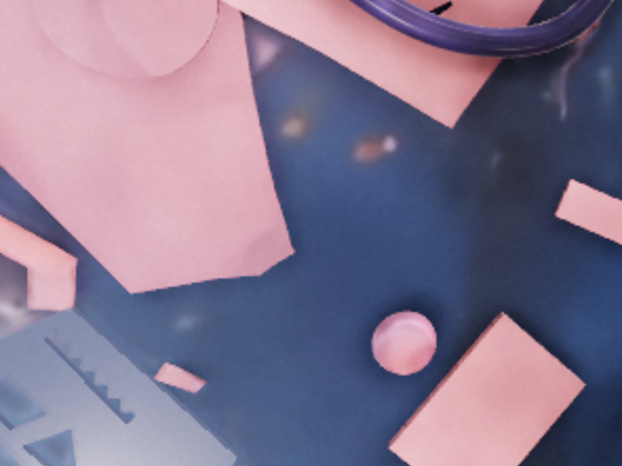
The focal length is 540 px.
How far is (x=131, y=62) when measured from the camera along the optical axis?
0.164m

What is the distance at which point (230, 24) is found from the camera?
0.160 metres

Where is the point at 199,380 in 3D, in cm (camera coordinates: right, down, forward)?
(-3.0, 4.1, 18.3)

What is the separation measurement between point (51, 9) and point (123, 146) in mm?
44

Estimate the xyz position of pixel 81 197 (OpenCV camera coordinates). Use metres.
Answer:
(-0.064, -0.013, 0.176)

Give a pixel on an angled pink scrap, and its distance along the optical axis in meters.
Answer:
(53,285), 0.181 meters

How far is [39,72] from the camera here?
17.0 centimetres

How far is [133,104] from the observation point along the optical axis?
169 millimetres

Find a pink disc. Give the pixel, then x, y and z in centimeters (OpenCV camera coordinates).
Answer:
[79, 3], at (-6.5, -6.8, 16.3)

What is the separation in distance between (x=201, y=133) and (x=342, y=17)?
0.055m

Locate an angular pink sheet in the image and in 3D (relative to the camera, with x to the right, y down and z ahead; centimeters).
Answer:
(140, 157), at (-4.8, -2.5, 17.2)

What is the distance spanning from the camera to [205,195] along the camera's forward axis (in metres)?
0.171

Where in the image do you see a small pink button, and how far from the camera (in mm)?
(401,340), 167 mm

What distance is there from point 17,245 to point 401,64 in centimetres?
12.1

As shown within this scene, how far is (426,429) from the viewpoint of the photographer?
0.176 m

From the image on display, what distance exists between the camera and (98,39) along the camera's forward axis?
6.47 inches

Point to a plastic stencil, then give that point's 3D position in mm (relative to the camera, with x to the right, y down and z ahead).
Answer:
(140, 448), at (-46, 60, 189)

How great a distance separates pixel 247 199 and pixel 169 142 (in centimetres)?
2.8

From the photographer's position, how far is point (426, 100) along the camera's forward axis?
0.156 m
